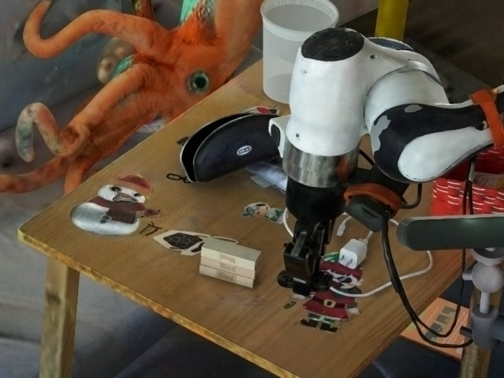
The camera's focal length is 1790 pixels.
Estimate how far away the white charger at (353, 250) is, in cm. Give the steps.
Real size ≈ 4.0 cm
Edge pixels: (349, 268), (356, 239)
Apparent size = √((356 − 349)² + (268 − 239)²) = 30 px
Depth = focal length × real size / apparent size = 1790 × 4.0 / 30 = 238.7 cm
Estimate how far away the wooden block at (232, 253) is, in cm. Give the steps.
Real size ≈ 7.8 cm
Edge pixels: (202, 245), (259, 261)
Apparent size = √((259 − 202)² + (261 − 245)²) = 59 px
Depth = focal length × real size / apparent size = 1790 × 7.8 / 59 = 236.6 cm
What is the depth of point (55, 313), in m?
2.492
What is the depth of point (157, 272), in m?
2.357
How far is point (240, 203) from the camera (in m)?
2.497
